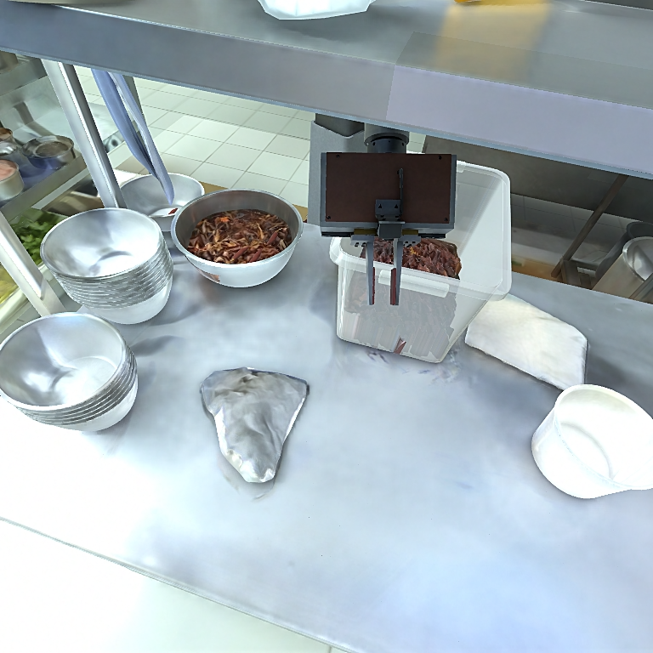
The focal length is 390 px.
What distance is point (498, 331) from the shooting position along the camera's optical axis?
69.7 cm

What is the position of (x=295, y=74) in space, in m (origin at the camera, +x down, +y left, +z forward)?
(-0.141, 0.017, 0.218)

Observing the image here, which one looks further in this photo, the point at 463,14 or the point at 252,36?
the point at 463,14

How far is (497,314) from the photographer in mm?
726

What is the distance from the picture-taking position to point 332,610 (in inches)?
17.21

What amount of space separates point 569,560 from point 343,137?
3.392ft

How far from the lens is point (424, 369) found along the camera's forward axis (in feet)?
2.149

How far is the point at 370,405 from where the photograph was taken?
60.4 cm

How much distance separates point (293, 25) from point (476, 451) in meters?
0.548

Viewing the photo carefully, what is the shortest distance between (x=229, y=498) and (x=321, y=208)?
380 millimetres

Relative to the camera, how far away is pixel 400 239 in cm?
44.4

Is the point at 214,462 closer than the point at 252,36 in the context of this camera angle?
No

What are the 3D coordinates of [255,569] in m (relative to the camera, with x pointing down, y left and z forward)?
(0.284, 0.083, 0.457)

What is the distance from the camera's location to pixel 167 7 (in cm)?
24.1

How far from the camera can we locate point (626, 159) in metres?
0.204

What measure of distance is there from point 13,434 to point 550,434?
0.731m

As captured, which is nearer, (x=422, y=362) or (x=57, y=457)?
(x=57, y=457)
